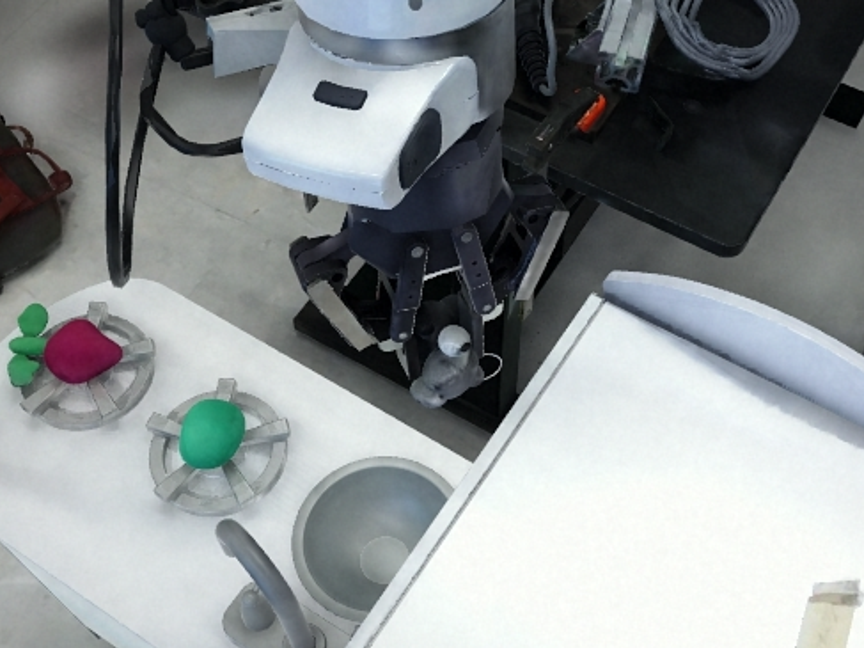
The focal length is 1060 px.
From the image, the width of the green toy at pixel [224, 426] is estimated at 2.3 inches.
A string stretched from the green toy at pixel [224, 426] to the pink plush beet at pixel [64, 348] would measure 7.4 inches.
Relative to the camera, the pink plush beet sits at a depth of 40.3 inches.
